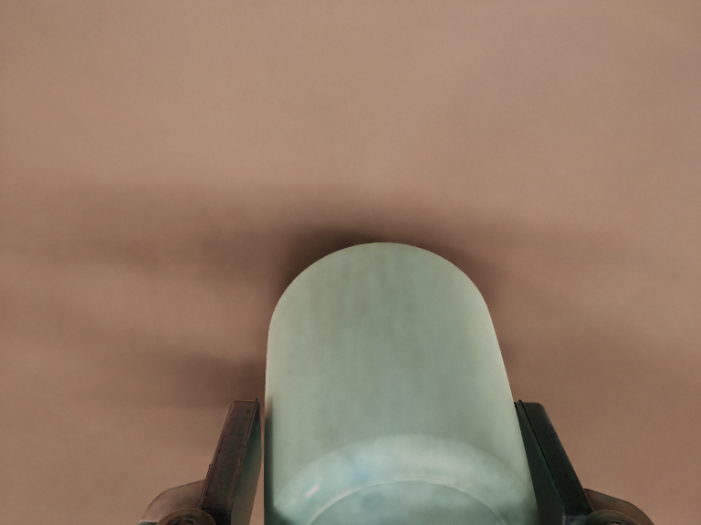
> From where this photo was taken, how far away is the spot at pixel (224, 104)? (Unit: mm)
Approximately 172 mm
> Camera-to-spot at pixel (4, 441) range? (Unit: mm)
Approximately 218 mm
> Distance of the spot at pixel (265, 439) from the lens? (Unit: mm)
Approximately 135 mm
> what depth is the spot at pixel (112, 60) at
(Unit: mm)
Approximately 168 mm
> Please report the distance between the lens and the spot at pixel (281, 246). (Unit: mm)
Approximately 189 mm
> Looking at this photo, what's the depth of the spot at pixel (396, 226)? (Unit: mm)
Approximately 187 mm
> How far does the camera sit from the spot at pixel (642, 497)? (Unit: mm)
Approximately 229 mm
